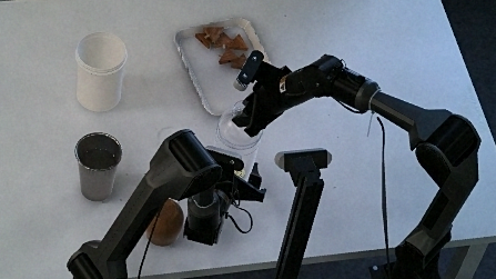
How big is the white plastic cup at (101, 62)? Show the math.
Actual size ≈ 16.7 cm
Opposite edges: (101, 31), (101, 112)
Apparent size = 112 − 31 = 81 px
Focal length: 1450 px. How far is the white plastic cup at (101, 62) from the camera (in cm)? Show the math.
Distance from the camera = focal length × actual size ÷ apparent size = 1450 × 16.7 ÷ 81 = 299.0 cm
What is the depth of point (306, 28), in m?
3.108
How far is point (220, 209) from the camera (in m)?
2.641
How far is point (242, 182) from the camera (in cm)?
273.2
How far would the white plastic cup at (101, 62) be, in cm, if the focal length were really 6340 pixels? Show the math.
Distance from the camera = focal length × actual size ÷ apparent size = 6340 × 16.7 ÷ 81 = 1307.1 cm
